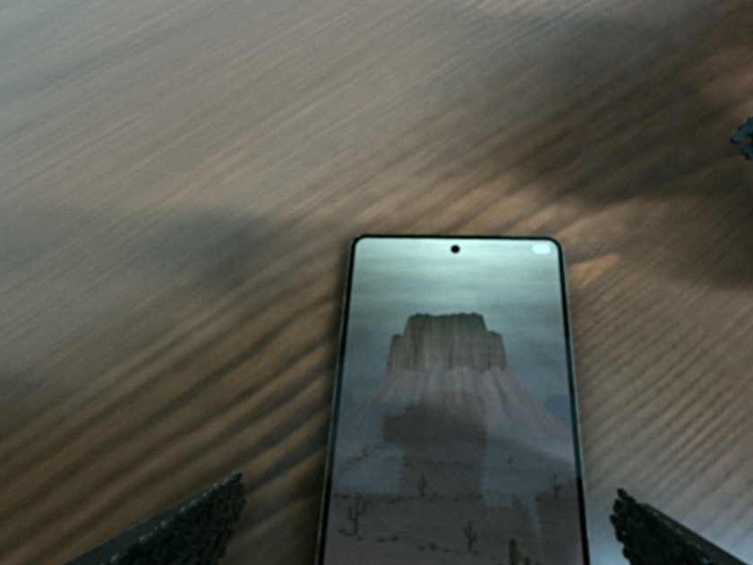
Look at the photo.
1. How far apart are the jaw tips and the phone? Answer in cm.
1.5
2. Robot, is the point at (546,349) under 4 cm from your finger tips? Yes or no?
No.
3. Looking down from my wrist, is the point at (69,478) off to my left? Yes or no?
Yes.
4. Give the lateral move that would center the gripper on the point at (492,257). Answer in cm. Count right as positive.
2.2
5. What vertical jog, in the tool frame, puts the fingertips in line with the point at (492,257)? Answer in cm. Use signs: + is up.
5.8
6. Would a 3 cm advance of the TCP along its approach vector fall short of the point at (492,257)? Yes or no?
Yes.
